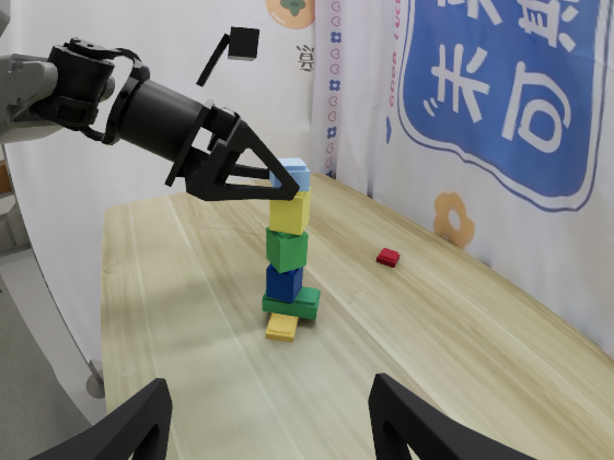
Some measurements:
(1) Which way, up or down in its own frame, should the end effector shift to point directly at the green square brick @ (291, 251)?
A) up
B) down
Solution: B) down
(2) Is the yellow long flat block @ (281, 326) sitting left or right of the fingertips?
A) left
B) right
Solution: B) right
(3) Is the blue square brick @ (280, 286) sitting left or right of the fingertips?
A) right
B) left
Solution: A) right
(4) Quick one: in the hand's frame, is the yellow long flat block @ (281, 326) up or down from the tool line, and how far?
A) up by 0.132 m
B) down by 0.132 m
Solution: B) down by 0.132 m
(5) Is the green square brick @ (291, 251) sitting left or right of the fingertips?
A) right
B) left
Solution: A) right
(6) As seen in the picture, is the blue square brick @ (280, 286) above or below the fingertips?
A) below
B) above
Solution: B) above
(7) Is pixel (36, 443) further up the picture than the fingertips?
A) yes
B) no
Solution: B) no
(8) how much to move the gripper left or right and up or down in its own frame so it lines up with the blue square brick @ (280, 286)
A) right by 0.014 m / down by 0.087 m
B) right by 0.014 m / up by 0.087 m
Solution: A) right by 0.014 m / down by 0.087 m
